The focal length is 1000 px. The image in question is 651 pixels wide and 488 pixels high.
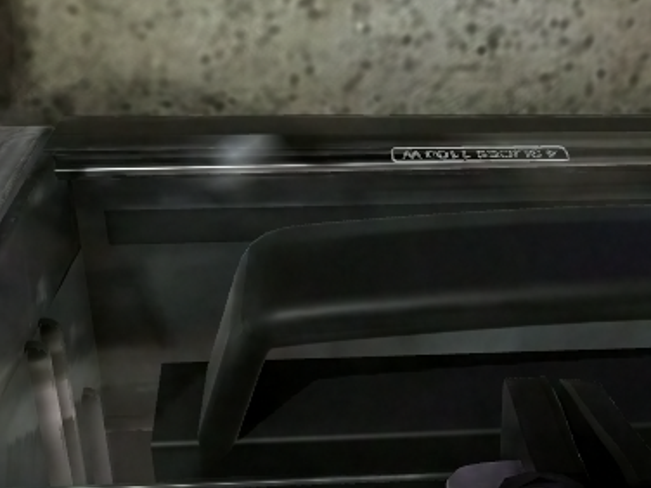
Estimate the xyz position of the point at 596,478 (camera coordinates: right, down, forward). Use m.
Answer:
(0.040, 0.034, 0.142)

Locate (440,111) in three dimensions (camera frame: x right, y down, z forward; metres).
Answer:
(0.046, -0.052, 0.394)

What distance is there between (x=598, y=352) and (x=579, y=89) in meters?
0.19

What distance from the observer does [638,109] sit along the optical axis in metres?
0.39

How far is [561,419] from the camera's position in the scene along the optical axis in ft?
0.48

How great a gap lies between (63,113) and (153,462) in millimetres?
214

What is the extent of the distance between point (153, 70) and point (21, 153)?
0.243ft

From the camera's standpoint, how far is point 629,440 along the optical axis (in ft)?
0.46

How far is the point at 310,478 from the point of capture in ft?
0.70

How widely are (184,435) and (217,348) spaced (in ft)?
0.07

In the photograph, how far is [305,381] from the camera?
0.732ft

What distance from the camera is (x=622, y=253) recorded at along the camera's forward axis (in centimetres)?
19.0

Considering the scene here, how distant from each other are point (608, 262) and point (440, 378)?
0.171 ft

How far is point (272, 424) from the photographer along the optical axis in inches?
8.46

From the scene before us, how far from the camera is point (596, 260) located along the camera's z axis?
0.618ft

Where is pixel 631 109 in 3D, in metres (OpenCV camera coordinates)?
(0.122, -0.054, 0.393)

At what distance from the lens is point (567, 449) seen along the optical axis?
138mm

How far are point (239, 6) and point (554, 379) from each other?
0.21 m
